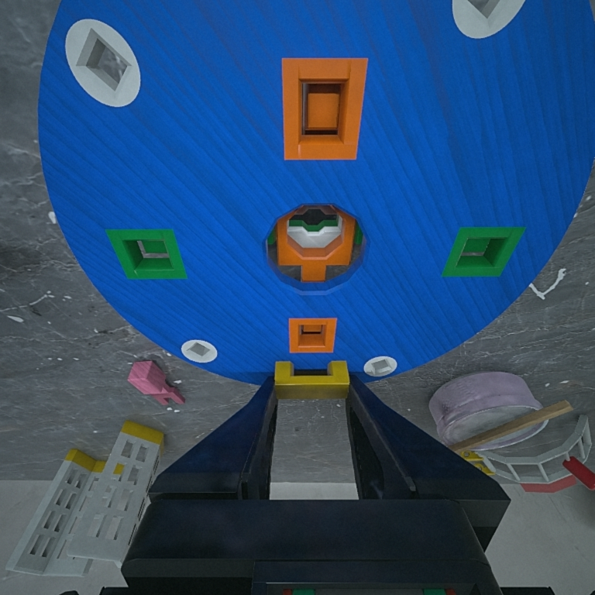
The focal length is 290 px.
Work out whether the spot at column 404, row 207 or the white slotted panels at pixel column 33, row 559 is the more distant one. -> white slotted panels at pixel column 33, row 559
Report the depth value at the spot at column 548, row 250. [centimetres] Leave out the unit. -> 10.2
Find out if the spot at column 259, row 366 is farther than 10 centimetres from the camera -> Yep
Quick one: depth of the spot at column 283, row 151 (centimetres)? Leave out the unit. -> 8.1
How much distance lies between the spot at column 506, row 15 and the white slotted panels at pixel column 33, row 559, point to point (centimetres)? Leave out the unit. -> 49.8
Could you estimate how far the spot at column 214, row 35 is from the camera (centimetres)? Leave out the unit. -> 6.5
